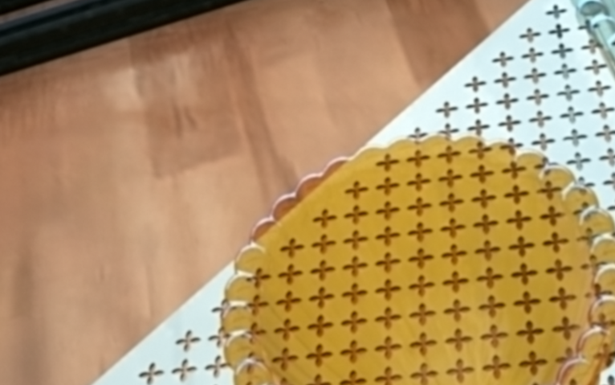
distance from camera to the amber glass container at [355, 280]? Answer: It's roughly 235 millimetres from the lens.
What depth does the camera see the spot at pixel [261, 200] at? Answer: I'd estimate 541 millimetres.
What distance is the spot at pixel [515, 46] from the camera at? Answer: Roughly 370 millimetres from the viewpoint.
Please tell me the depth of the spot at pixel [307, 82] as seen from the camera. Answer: Around 584 millimetres.
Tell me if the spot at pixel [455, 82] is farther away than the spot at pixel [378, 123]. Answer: nope
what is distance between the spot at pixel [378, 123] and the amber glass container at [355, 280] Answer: ~323 millimetres
